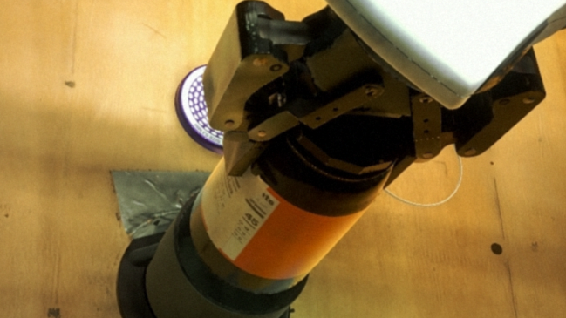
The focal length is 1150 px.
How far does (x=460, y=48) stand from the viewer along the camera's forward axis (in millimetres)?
350

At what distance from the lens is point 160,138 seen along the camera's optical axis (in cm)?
71.8

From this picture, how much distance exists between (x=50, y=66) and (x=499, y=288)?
12.78 inches

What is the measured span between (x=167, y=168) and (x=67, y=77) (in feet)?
0.274

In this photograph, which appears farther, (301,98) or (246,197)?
(246,197)

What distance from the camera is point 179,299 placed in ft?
2.017

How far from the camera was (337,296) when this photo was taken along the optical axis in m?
0.711

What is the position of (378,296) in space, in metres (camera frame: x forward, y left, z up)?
(0.723, -0.060, -0.086)

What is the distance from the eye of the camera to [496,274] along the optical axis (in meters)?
0.769

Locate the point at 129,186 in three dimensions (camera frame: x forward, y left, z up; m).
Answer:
(0.693, 0.092, -0.016)

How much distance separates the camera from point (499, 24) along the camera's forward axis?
355 mm

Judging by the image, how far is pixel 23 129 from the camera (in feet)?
2.245

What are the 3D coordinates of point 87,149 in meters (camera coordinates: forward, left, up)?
(0.694, 0.117, 0.006)

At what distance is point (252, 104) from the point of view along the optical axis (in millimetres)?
501

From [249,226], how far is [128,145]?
7.16 inches

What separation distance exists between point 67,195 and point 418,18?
0.370m

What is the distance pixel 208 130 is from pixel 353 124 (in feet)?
0.721

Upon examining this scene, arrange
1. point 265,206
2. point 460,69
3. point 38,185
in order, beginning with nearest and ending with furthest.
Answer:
point 460,69 < point 265,206 < point 38,185

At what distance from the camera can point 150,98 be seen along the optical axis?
731mm

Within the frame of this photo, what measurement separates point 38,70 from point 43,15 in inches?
1.68

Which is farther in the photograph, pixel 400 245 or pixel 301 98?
pixel 400 245

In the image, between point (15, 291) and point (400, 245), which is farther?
point (400, 245)

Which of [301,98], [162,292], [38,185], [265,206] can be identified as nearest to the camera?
[301,98]
